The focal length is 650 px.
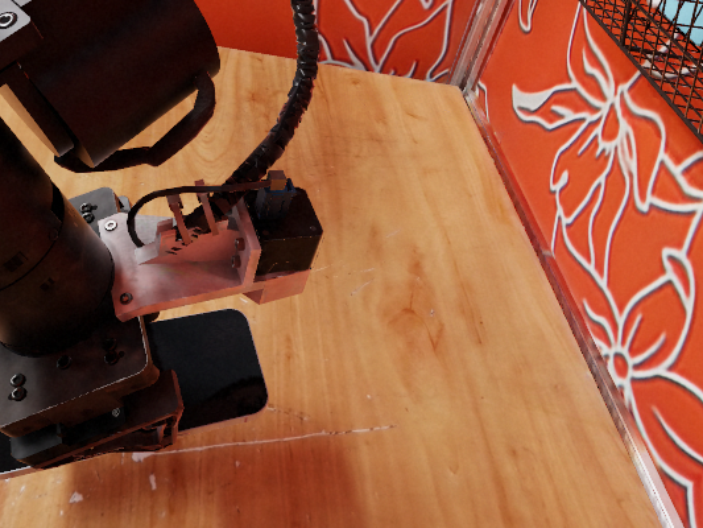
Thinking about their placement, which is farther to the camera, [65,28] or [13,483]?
[13,483]

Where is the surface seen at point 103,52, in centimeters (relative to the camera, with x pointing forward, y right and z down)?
(20.4, -7.8, -6.7)

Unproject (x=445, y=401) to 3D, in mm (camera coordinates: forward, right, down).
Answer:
(498, 72, 106)

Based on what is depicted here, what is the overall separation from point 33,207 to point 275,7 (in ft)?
2.311

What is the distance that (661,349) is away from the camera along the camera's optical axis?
21.08 inches

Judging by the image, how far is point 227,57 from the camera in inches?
31.46

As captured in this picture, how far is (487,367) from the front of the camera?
535mm

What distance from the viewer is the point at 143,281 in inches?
10.61

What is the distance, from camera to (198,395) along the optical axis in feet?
1.173

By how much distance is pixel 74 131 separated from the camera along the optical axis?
20.6 cm

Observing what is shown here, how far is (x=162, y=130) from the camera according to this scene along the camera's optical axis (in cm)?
65.9

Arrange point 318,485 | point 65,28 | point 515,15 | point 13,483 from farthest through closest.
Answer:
point 515,15, point 318,485, point 13,483, point 65,28

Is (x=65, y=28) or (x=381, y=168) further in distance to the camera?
(x=381, y=168)

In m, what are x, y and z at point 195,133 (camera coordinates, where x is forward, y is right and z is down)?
(0.239, -0.057, -0.048)

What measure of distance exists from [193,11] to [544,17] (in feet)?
2.157

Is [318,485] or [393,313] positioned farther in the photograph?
[393,313]

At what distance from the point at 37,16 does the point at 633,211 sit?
52.8 cm

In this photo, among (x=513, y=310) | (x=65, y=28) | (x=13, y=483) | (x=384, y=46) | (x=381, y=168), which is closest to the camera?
(x=65, y=28)

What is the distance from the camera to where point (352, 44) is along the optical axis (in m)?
0.896

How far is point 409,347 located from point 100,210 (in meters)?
0.297

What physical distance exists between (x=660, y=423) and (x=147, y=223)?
17.34 inches

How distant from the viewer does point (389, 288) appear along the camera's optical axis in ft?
1.883

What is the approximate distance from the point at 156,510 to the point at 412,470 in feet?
0.557
